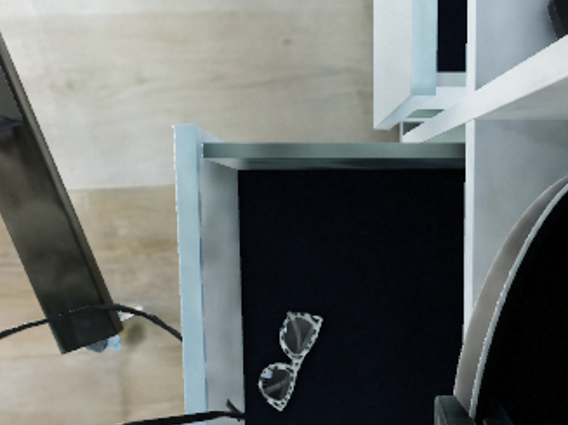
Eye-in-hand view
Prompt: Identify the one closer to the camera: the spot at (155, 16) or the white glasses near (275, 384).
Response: white glasses near (275, 384)

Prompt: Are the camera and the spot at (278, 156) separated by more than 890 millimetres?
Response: no

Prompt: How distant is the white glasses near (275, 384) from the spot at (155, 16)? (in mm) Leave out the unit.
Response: 513

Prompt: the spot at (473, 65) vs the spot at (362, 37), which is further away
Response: spot at (362, 37)

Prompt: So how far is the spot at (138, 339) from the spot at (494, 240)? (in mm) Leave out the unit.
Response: 581

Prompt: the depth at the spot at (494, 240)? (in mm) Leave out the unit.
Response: 402

